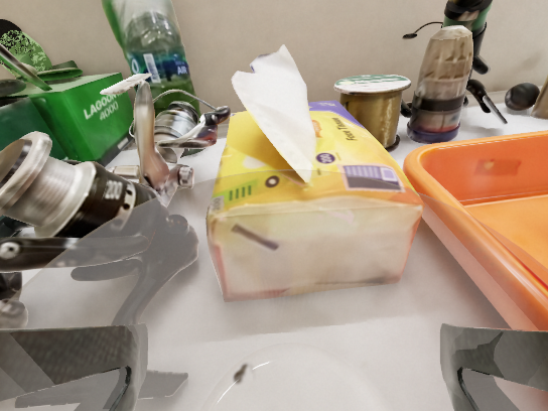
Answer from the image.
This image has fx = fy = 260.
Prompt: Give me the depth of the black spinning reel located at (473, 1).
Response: 22.9 cm.

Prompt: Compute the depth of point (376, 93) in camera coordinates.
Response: 24.1 cm.

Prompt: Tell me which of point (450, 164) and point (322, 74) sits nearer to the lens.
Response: Point (450, 164).

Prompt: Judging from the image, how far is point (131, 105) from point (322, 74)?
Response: 28.7 cm.

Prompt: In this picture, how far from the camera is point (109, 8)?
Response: 25.2 cm.

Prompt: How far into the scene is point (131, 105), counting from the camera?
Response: 40.5 cm.

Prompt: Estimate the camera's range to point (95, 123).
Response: 32.3 cm.

